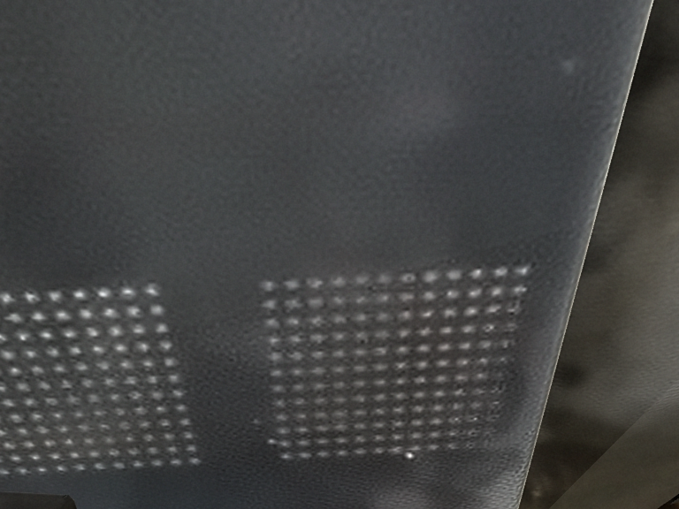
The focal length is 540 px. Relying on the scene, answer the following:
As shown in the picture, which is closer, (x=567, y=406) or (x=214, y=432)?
(x=214, y=432)

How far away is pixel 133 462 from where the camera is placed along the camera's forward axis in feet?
0.582

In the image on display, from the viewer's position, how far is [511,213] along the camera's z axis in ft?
0.433

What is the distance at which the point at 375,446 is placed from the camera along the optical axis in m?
0.179

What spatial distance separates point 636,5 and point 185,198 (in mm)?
103

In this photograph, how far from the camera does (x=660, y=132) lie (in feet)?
0.525

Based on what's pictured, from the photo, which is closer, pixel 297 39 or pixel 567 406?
pixel 297 39

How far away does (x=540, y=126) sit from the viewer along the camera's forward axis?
12.0 centimetres

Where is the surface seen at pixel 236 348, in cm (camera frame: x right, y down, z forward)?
(-2.9, 2.6, 15.2)

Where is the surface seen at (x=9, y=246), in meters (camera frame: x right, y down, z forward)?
(-0.079, -0.002, 0.130)

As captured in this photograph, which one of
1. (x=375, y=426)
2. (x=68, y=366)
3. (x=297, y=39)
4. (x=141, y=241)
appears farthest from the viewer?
(x=375, y=426)

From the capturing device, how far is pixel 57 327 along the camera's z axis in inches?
5.70

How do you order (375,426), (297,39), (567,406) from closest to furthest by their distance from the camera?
(297,39) → (375,426) → (567,406)

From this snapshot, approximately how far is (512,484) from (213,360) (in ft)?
0.387

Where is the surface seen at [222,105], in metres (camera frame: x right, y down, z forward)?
(-0.025, -0.031, 0.114)

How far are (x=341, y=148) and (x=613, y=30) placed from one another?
0.060m

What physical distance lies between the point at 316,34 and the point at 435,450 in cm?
13.7

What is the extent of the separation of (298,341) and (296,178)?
50 mm

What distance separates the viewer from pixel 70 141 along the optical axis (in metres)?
0.117

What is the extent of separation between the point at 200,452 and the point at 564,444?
220 millimetres

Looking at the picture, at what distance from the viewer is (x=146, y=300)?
0.463 feet

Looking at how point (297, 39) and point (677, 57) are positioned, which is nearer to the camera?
point (297, 39)

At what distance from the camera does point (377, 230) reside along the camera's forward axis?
13.3cm
